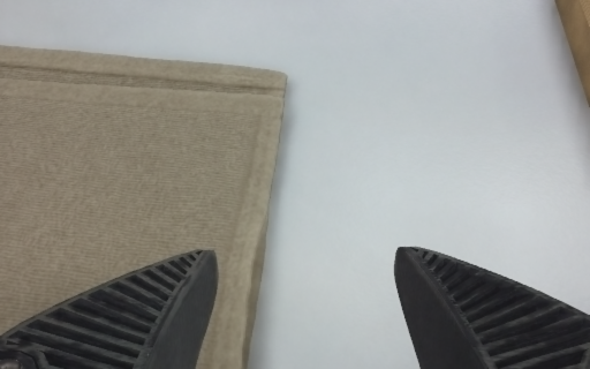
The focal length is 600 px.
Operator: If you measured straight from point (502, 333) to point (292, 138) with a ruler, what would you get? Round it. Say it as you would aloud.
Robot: Twenty-three centimetres
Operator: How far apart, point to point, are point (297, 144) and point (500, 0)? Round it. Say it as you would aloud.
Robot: Twenty centimetres
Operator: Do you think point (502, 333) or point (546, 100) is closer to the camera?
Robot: Point (502, 333)
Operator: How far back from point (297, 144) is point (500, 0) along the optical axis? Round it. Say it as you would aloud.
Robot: Ten centimetres
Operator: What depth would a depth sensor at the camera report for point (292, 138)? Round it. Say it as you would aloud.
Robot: Thirty-three centimetres
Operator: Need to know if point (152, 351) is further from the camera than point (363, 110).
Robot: No
